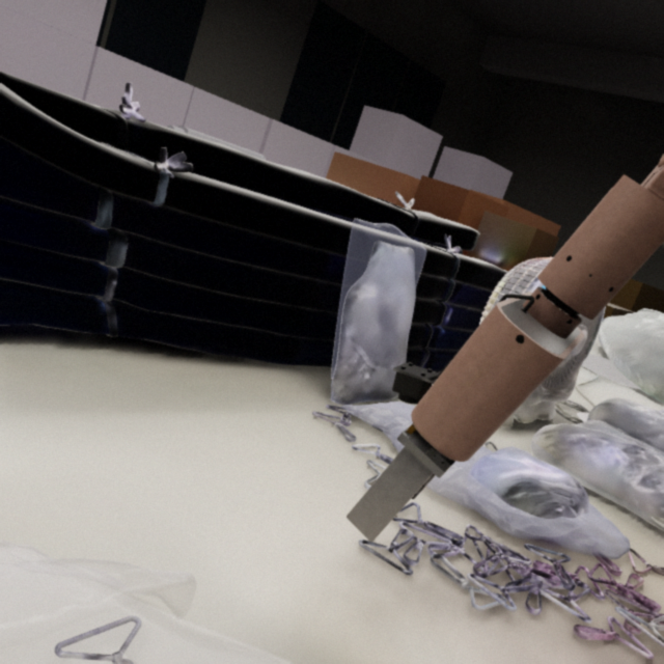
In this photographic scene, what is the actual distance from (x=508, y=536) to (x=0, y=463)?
1.491ft

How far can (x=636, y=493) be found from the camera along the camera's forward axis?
2.748 feet

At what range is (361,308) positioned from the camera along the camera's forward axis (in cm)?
89.8

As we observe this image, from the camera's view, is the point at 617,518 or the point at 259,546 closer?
the point at 259,546

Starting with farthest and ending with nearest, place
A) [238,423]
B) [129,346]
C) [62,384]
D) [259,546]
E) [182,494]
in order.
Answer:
[129,346] → [238,423] → [62,384] → [182,494] → [259,546]

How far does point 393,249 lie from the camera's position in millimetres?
936

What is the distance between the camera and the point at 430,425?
43.4 centimetres

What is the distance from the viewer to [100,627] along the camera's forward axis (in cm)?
35.4

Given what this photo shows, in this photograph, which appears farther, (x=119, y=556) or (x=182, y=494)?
(x=182, y=494)

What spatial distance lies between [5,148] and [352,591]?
0.49 metres

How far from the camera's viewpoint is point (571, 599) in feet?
1.86

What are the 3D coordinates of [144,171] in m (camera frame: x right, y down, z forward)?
(-0.197, -0.169, 0.713)

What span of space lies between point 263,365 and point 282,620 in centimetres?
51.5

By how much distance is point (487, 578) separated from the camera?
1.843 feet

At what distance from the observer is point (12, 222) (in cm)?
64.1

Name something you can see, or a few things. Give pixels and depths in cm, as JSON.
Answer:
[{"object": "metal hook", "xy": [393, 544], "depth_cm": 55.2}, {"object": "standing clear bag", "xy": [369, 315], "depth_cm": 90.4}]

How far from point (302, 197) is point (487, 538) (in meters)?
0.59

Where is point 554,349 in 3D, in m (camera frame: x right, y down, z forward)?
(0.136, 0.010, 0.414)
